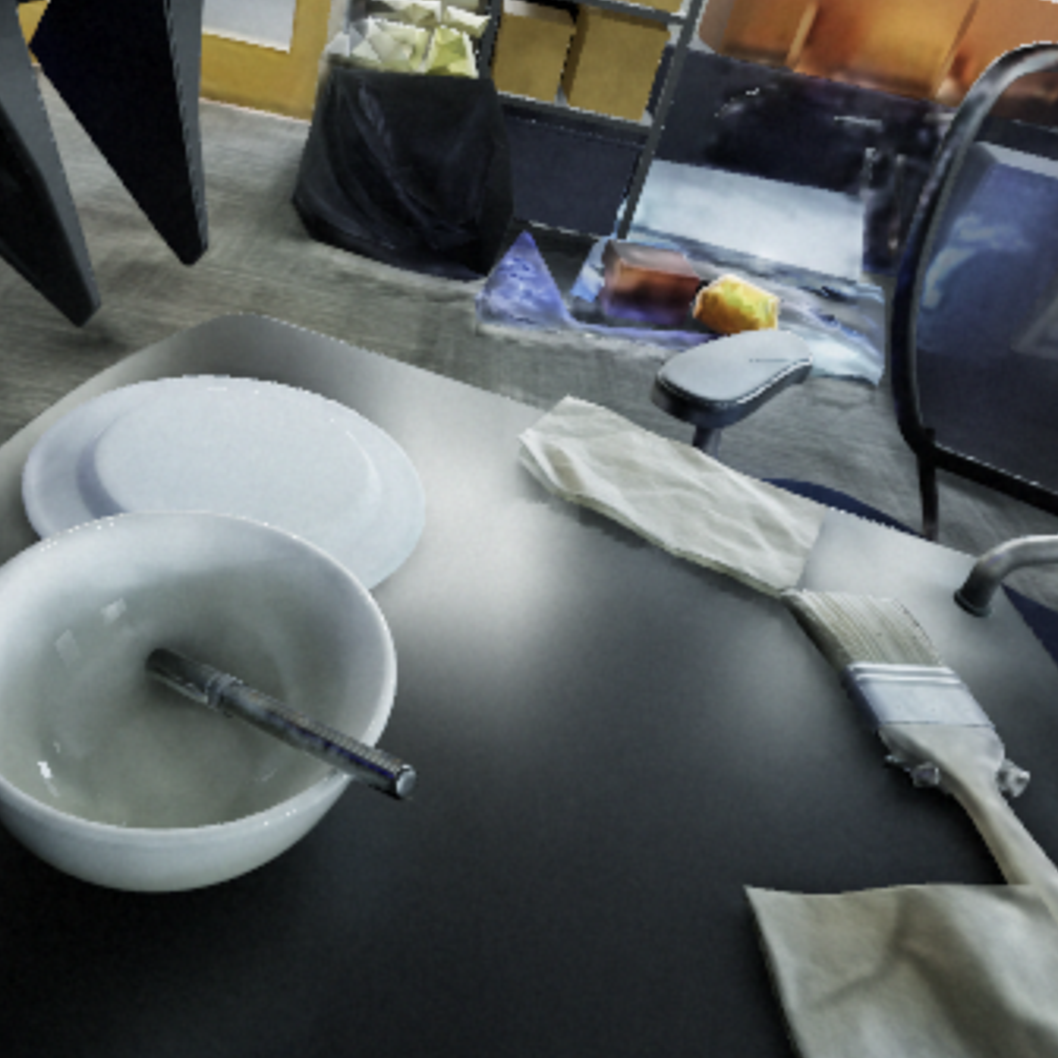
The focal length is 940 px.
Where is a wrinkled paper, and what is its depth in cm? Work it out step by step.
Position in the image: (650, 492)
Edge pixels: (526, 431), (808, 556)
Span in pixels = √((808 − 526)² + (556 − 431)²) = 308 px
Actual span ≈ 16.5 cm
Depth = focal length × actual span ÷ span in pixels = 940 × 16.5 ÷ 308 = 50.4 cm
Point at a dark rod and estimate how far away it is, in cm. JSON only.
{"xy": [395, 776], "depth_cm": 23.5}
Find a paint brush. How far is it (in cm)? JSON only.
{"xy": [905, 662], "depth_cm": 42.6}
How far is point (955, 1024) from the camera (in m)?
0.291
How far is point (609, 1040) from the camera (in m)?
0.275
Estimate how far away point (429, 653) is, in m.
0.393
